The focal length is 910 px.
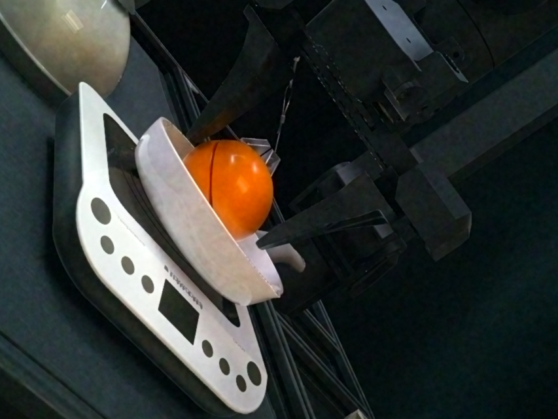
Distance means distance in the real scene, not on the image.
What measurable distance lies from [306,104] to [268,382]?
0.605 metres

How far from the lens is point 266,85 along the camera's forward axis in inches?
20.16

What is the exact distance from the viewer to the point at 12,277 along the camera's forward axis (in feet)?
1.228

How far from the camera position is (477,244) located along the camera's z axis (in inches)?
36.49

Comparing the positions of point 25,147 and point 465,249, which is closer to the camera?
point 25,147

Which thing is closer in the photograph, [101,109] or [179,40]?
[101,109]

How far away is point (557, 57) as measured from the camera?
2.297 ft

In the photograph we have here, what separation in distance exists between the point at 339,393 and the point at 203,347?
0.319 m

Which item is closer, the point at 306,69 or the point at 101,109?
the point at 101,109

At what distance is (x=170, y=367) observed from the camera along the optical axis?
0.430m

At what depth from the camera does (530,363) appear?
0.824 m

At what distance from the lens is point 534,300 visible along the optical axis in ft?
2.843

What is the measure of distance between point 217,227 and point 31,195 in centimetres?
9.4

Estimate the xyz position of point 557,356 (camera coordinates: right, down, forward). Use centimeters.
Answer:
(24.7, 13.0, 80.5)

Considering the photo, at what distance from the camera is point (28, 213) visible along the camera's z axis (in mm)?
432

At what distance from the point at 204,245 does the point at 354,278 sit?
287 mm

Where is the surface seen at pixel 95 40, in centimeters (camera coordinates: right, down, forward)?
(-11.4, -10.5, 57.0)

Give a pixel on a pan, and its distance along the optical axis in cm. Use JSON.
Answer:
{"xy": [177, 196], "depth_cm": 44.5}
